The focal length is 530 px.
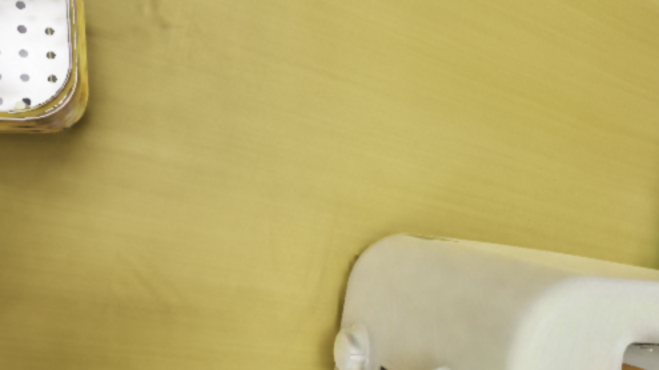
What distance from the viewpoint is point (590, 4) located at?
15.71 inches

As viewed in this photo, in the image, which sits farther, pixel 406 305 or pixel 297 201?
pixel 297 201

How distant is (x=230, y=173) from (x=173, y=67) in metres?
0.065

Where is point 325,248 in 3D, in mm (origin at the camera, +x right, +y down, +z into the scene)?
(-2, 39, 325)

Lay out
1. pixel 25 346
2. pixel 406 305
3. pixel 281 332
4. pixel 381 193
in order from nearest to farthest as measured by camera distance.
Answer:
1. pixel 406 305
2. pixel 25 346
3. pixel 281 332
4. pixel 381 193

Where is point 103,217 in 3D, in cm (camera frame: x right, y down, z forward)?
(-11.8, 1.7, 28.1)

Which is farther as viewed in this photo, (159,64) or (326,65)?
(326,65)

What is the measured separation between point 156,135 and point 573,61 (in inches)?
11.98

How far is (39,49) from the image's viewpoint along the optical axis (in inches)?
10.20

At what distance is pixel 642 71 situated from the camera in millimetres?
420

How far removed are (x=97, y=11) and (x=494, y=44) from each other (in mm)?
251

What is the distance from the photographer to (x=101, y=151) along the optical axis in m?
0.281

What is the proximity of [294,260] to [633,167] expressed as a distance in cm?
29.3

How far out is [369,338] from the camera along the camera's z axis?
27.8cm

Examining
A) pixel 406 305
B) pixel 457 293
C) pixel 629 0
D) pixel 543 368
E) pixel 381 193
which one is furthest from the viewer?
pixel 629 0

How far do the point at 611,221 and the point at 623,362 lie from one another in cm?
19.7

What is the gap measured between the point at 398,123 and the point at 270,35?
0.097 m

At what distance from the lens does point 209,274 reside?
30.1 centimetres

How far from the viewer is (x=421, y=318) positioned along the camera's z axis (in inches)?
9.28

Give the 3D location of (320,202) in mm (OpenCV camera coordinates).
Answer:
(-6, 11, 324)

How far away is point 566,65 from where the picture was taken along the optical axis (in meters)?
0.392

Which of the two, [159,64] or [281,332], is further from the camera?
[281,332]

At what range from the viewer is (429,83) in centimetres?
35.0
